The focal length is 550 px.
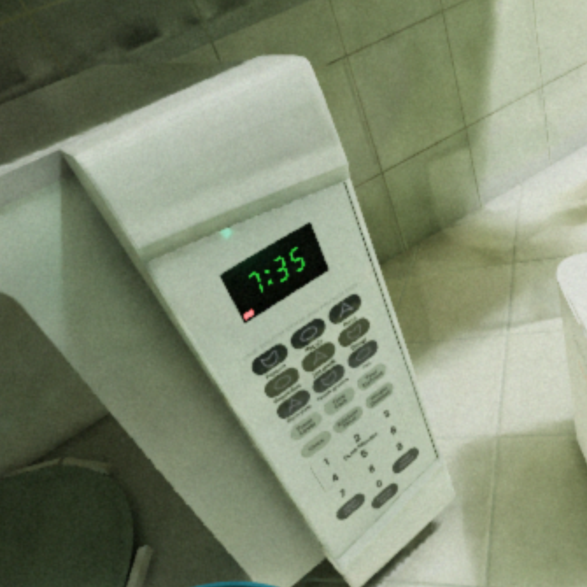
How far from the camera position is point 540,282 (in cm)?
47.1

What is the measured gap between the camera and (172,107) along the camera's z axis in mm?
178

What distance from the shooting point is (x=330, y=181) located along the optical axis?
7.95 inches

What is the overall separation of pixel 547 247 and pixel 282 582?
394mm

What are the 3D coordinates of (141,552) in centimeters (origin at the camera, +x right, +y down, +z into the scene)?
(-8.7, 15.4, 32.4)

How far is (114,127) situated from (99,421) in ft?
1.122

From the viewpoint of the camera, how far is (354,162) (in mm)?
555

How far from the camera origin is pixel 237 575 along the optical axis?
0.290m

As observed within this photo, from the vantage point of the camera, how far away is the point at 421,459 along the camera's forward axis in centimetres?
27.1

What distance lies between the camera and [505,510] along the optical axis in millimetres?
302

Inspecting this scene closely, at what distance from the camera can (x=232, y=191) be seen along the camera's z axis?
184 mm

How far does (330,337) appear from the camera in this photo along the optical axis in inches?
8.72

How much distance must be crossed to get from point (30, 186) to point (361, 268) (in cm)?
11.2

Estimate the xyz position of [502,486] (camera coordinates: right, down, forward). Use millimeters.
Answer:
(131, 121, 317)

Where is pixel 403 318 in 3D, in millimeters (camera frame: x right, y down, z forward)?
(106, 25, 507)
